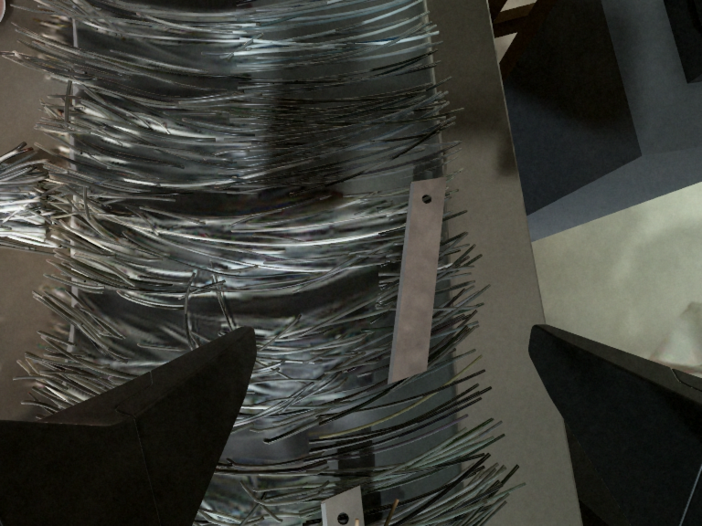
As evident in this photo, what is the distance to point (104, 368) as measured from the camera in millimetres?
177

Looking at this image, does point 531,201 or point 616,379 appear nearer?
point 616,379

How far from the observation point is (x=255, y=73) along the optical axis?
19.5 centimetres

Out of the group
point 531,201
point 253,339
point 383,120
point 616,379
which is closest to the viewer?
point 616,379

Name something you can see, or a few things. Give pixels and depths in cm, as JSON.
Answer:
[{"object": "brown metal blade", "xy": [427, 228], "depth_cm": 17.7}]

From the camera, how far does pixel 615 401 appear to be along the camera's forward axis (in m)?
0.075

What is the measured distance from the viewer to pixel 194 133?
0.621 feet

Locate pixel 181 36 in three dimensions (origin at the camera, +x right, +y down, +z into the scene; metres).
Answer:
(-0.098, -0.131, 0.199)

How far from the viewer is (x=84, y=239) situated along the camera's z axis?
19.0cm

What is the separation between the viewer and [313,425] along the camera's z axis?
0.167 metres

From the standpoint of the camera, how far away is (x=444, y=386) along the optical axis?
183mm

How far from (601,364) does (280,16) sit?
0.737 feet

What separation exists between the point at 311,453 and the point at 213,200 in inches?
5.59

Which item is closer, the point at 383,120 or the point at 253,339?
the point at 253,339

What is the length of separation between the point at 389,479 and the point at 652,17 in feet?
1.039

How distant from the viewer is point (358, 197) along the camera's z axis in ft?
0.617

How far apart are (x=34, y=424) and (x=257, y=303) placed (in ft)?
0.453

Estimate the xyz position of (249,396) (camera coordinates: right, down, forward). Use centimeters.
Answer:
(-5.2, 6.9, 17.7)
